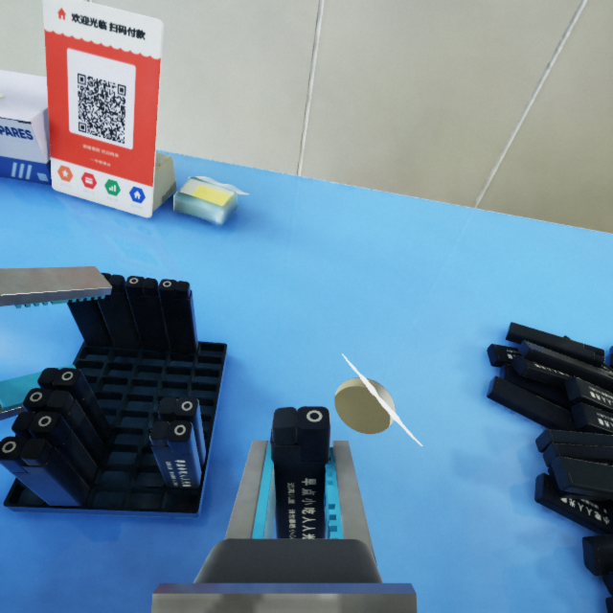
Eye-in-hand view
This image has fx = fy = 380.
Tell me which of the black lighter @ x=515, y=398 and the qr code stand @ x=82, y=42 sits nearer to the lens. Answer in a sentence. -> Of the black lighter @ x=515, y=398 and the qr code stand @ x=82, y=42, the lower depth value goes to the black lighter.
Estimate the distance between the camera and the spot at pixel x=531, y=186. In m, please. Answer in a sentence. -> Relative to the camera, the spot at pixel x=531, y=186 sits at a depth of 0.813 m.
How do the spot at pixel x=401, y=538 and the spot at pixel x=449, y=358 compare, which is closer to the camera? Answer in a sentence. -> In the comparison between the spot at pixel x=401, y=538 and the spot at pixel x=449, y=358, the closer to the camera is the spot at pixel x=401, y=538.
